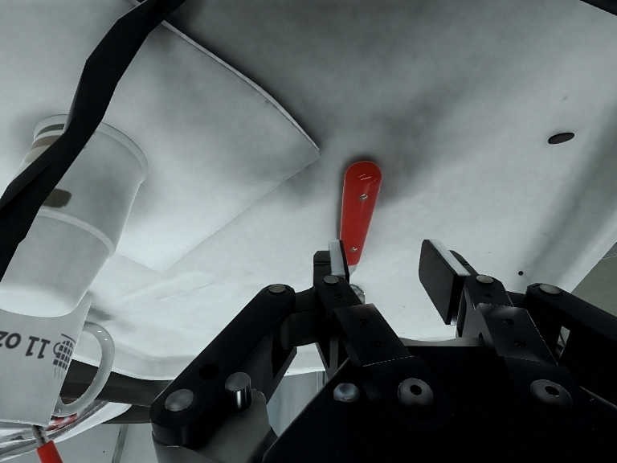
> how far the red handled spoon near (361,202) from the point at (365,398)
10.9 cm
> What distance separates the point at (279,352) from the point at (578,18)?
14.4 cm
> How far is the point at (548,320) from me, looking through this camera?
11.1 cm
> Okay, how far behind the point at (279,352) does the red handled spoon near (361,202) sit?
5.5 cm
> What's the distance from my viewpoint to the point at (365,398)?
7.7 cm
